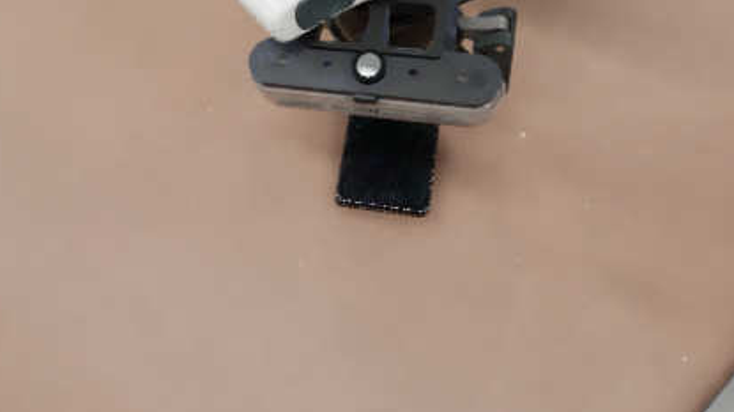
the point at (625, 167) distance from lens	0.427 m
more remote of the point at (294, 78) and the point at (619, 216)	the point at (619, 216)
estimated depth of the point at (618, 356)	0.387 m
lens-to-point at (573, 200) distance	0.421 m
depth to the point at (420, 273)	0.410 m
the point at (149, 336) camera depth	0.404 m
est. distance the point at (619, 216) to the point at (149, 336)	0.352 m
